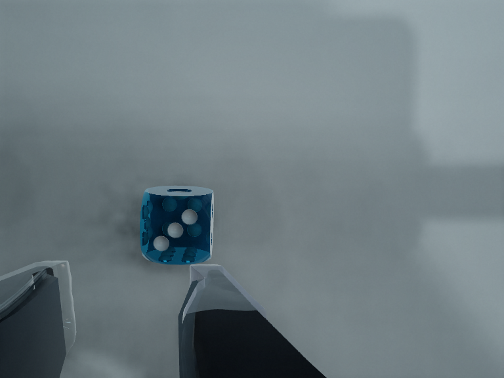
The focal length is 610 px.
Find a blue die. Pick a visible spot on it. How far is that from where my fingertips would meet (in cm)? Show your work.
Where the fingertips would meet: at (133, 310), depth ~ 8.0 cm
Blue die: at (163, 232), depth ~ 10.2 cm
Ahead = object depth - fingertip depth = 10.2 - 8.0 = 2.2 cm
Right of the fingertips ~ 0.1 cm
Down from the fingertips ~ -0.9 cm
Distance = sqrt(ahead**2 + right**2 + down**2) = sqrt(2.2**2 + 0.1**2 + (-0.9)**2) = 2.4 cm
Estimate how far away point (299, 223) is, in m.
0.12
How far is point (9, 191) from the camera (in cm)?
11.3
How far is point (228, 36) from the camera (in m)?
0.11
